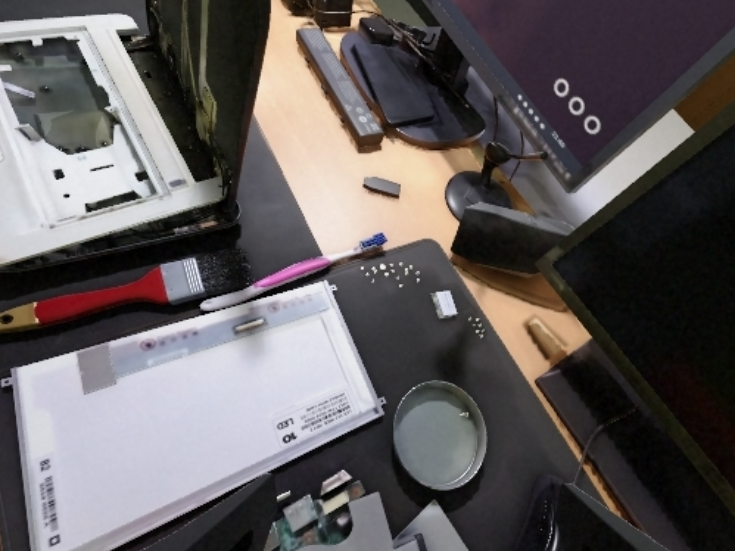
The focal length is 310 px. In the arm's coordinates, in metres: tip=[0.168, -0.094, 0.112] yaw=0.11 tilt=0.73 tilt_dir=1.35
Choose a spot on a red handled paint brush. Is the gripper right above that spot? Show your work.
Red handled paint brush: pixel (190, 279)
Spot straight below the gripper: (348, 461)
Gap right in the image ≈ -0.159 m
Gap up in the image ≈ 0.140 m
Image right, in the arm's axes = (cos(yaw), sin(yaw)) = (cos(0.11), sin(0.11)) = (0.994, 0.110)
Image up, in the arm's axes = (-sin(yaw), cos(yaw)) = (-0.110, 0.994)
Move = gap right × image right + gap up × image up = -0.159 × (0.994, 0.110) + 0.140 × (-0.110, 0.994) = (-0.173, 0.122) m
New position = tip + move = (0.168, -0.094) + (-0.173, 0.122) = (-0.005, 0.028) m
Distance to move = √((-0.173)² + 0.122²) = 0.212 m
Lined up (within 0.02 m)? 0.212 ≥ 0.02, so no
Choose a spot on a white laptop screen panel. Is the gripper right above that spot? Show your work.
White laptop screen panel: pixel (233, 419)
Spot straight below the gripper: (348, 461)
Gap right in the image ≈ -0.096 m
Gap up in the image ≈ 0.027 m
Image right, in the arm's axes = (cos(yaw), sin(yaw)) = (cos(0.11), sin(0.11)) = (0.994, 0.110)
Image up, in the arm's axes = (-sin(yaw), cos(yaw)) = (-0.110, 0.994)
Move = gap right × image right + gap up × image up = -0.096 × (0.994, 0.110) + 0.027 × (-0.110, 0.994) = (-0.098, 0.016) m
New position = tip + move = (0.168, -0.094) + (-0.098, 0.016) = (0.070, -0.078) m
Distance to move = √((-0.098)² + 0.016²) = 0.099 m
Lined up (within 0.02 m)? 0.099 ≥ 0.02, so no
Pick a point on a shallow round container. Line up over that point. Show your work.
Shallow round container: pixel (432, 432)
Spot straight below the gripper: (348, 461)
Gap right in the image ≈ 0.074 m
Gap up in the image ≈ 0.027 m
Image right, in the arm's axes = (cos(yaw), sin(yaw)) = (cos(0.11), sin(0.11)) = (0.994, 0.110)
Image up, in the arm's axes = (-sin(yaw), cos(yaw)) = (-0.110, 0.994)
Move = gap right × image right + gap up × image up = 0.074 × (0.994, 0.110) + 0.027 × (-0.110, 0.994) = (0.071, 0.035) m
New position = tip + move = (0.168, -0.094) + (0.071, 0.035) = (0.239, -0.059) m
Distance to move = √(0.071² + 0.035²) = 0.079 m
Lined up to begin with (within 0.02 m)? 0.079 ≥ 0.02, so no
